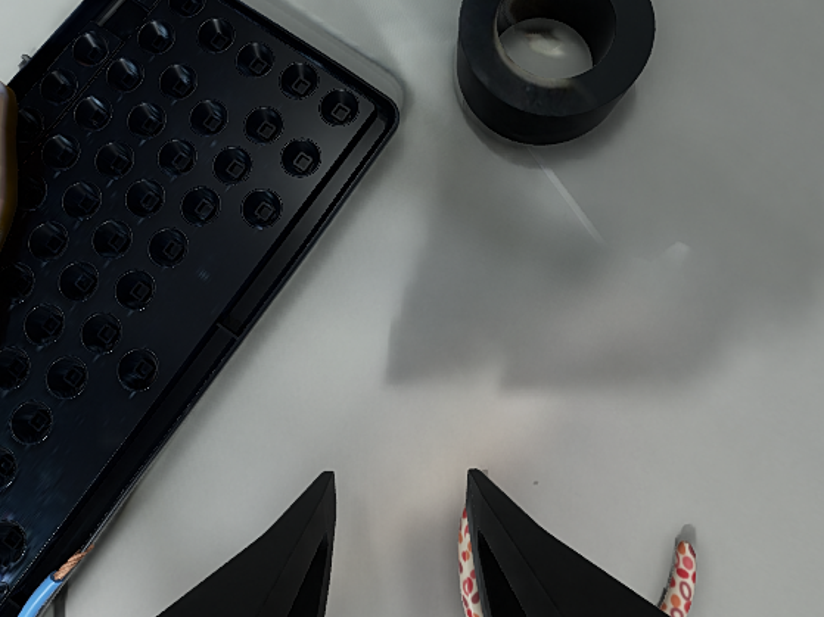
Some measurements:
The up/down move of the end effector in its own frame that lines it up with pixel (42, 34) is 140 mm up.
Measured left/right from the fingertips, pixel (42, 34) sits 153 mm to the left.
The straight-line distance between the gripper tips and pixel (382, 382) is 42 mm.
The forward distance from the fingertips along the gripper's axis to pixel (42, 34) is 113 mm.
